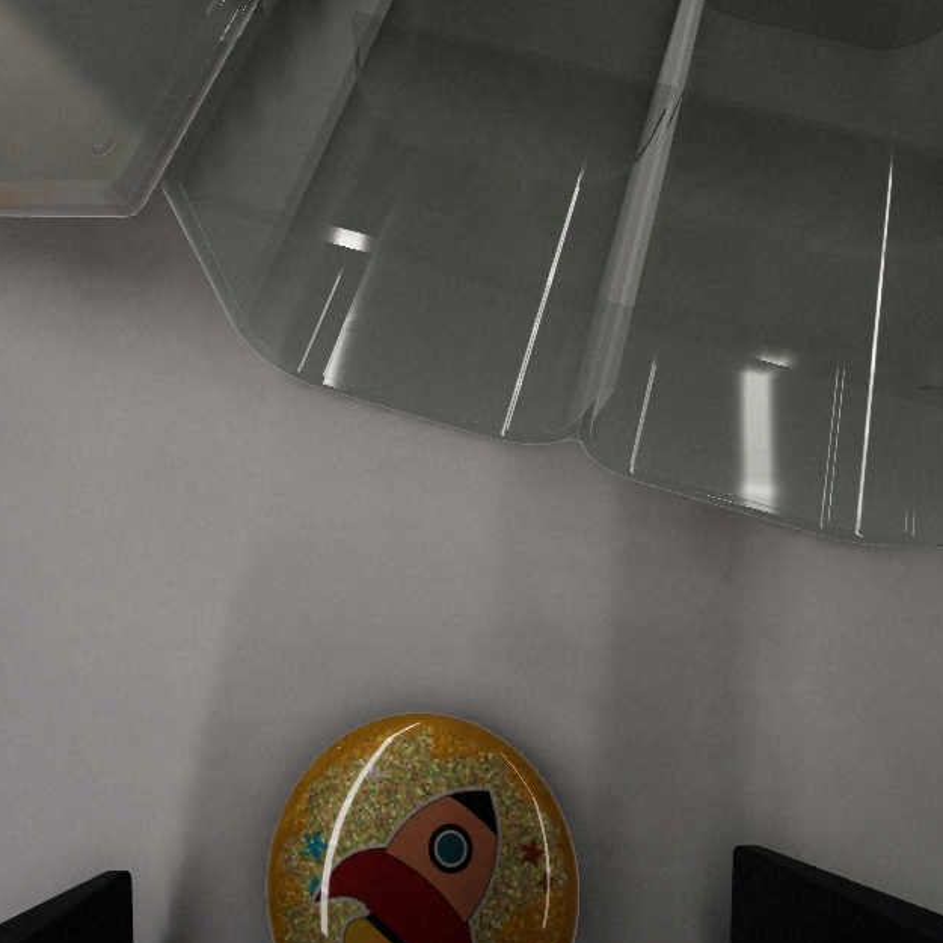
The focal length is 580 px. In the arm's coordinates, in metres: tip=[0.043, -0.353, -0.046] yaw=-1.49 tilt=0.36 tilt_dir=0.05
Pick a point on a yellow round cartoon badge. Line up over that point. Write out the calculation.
Yellow round cartoon badge: pixel (390, 915)
Going straight down, the gripper lands at: (428, 883)
Gap right in the picture ≈ -0.005 m
Gap up in the picture ≈ -0.005 m
Picture right, in the arm's axes = (cos(yaw), sin(yaw)) = (cos(-1.49), sin(-1.49)) = (0.081, -0.997)
Picture up, in the arm's axes = (-sin(yaw), cos(yaw)) = (0.997, 0.081)
Move = gap right · picture right + gap up · picture up = -0.005 · (0.081, -0.997) + (-0.005) · (0.997, 0.081) = (-0.005, 0.005) m
Goal = tip + move = (0.043, -0.353) + (-0.005, 0.005) = (0.038, -0.348) m
Distance to move = √((-0.005)² + 0.005²) = 0.007 m
Already lined up (within 0.02 m)? 0.007 < 0.02, so yes
